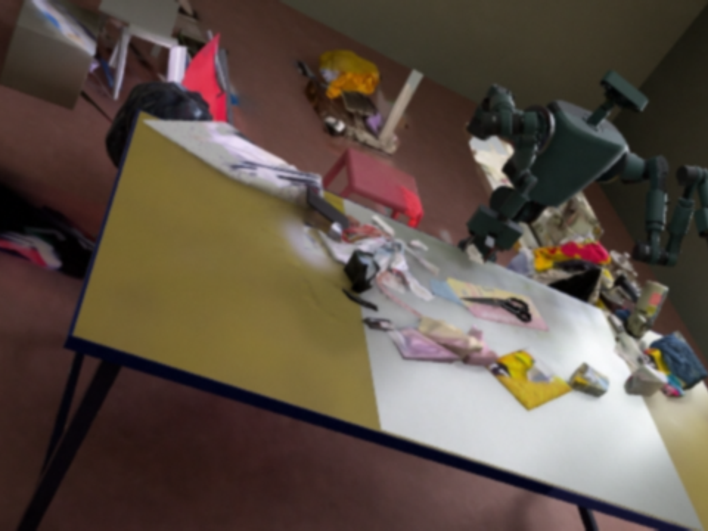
**the depth at the point at x=213, y=353? [m] Format: JSON**
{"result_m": 1.58}

**How far does the flat yellow printed rectangle located at x=545, y=385 lie from the point of view of this shot? [m] Format: JSON**
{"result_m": 2.12}

**Is the point at x=235, y=217 further away from the camera than the point at x=230, y=373? Format: JSON**
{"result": true}

**i need the depth for the point at x=219, y=149
[m] Format: JSON**
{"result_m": 2.18}

